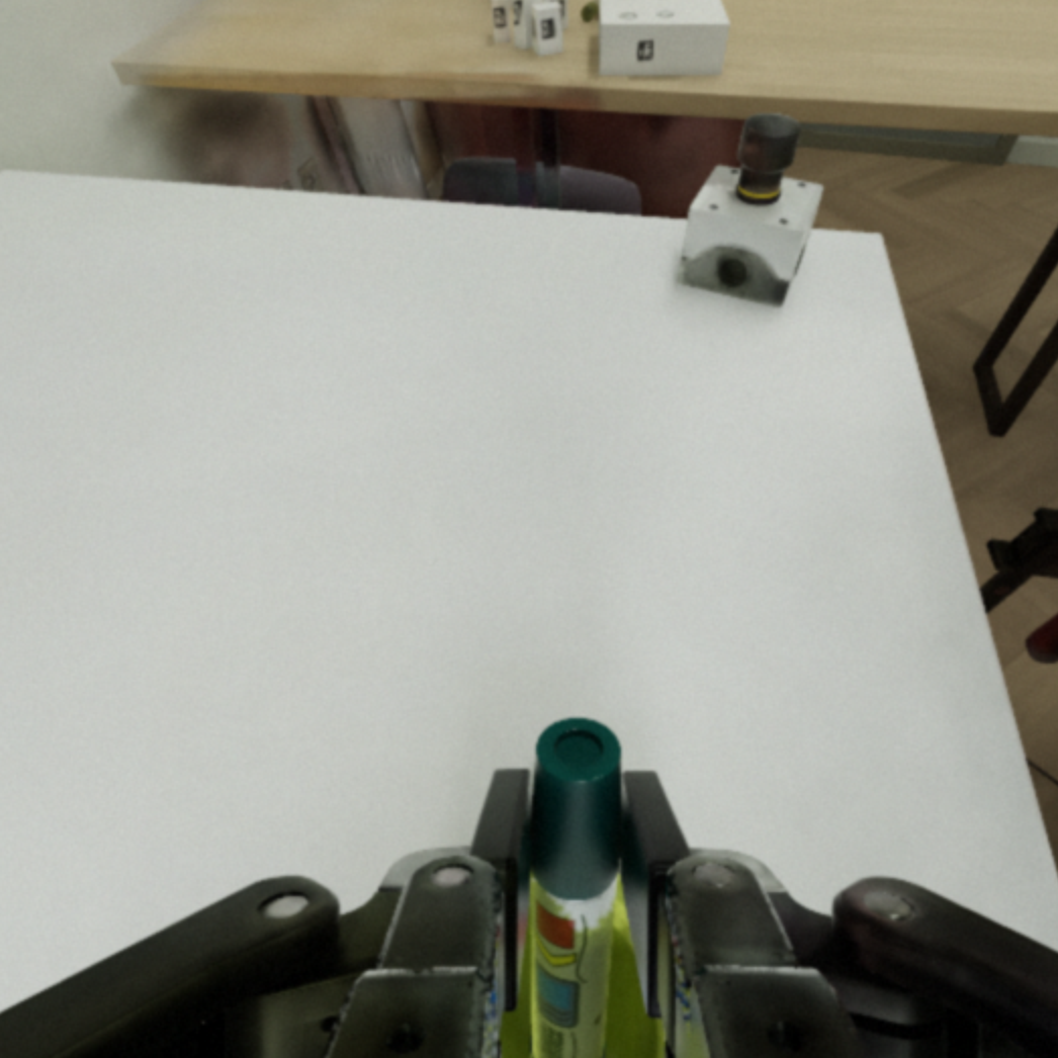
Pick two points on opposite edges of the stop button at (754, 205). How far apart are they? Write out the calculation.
True size: about 8.2 cm
Edges: (702, 190), (813, 223)
Apparent size = sqrt((813 - 702)^2 + (223 - 190)^2) = 116 px
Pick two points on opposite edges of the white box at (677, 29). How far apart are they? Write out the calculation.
True size: about 16.3 cm
Edges: (598, 29), (727, 29)
Apparent size = 727 - 598 = 129 px
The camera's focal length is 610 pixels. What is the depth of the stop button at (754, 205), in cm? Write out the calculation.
Distance from the camera = focal length * true size / apparent size = 610 * 8.2 / 116 = 43.1 cm
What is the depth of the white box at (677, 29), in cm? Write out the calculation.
Distance from the camera = focal length * true size / apparent size = 610 * 16.3 / 129 = 77.1 cm
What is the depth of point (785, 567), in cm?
32.6
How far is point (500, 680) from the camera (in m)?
0.290
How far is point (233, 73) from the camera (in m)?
0.855
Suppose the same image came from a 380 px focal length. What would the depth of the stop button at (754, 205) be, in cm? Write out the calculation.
Distance from the camera = focal length * true size / apparent size = 380 * 8.2 / 116 = 26.9 cm
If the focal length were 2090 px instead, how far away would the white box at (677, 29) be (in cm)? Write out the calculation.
Distance from the camera = focal length * true size / apparent size = 2090 * 16.3 / 129 = 264.1 cm
